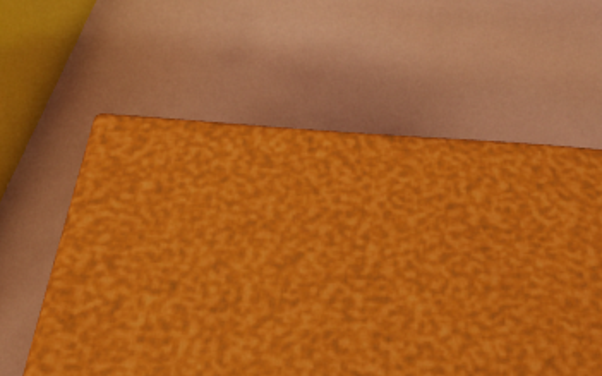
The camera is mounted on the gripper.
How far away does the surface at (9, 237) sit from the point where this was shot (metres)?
0.193 m

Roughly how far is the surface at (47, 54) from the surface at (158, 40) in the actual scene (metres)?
0.029 m

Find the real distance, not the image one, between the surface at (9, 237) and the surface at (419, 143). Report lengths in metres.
0.100 m

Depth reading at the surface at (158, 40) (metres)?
0.238 m

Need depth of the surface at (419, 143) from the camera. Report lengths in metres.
0.121 m

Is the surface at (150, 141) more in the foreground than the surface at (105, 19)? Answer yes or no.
yes

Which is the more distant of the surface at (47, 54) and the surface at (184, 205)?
the surface at (47, 54)

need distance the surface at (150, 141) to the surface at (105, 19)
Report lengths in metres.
0.130 m

